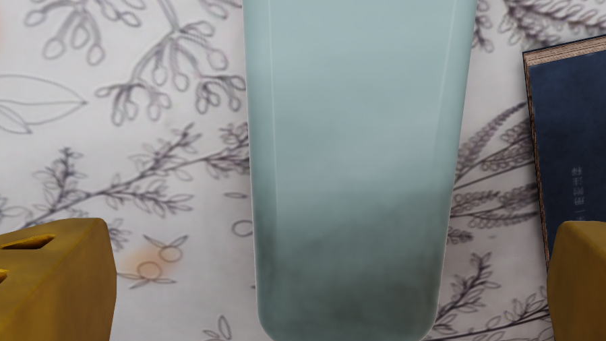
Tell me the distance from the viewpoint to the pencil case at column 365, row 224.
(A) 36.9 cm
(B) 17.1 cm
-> B
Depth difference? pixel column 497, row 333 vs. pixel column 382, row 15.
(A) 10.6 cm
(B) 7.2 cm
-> A
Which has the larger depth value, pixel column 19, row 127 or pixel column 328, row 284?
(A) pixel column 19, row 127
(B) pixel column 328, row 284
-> A
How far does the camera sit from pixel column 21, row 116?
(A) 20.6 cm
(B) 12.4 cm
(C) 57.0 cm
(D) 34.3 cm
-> A
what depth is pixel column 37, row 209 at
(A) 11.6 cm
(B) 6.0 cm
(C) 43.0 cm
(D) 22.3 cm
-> D
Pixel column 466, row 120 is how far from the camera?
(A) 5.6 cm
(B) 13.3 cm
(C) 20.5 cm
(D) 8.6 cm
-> C
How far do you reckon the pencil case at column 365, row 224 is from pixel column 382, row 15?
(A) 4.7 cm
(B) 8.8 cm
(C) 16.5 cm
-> A
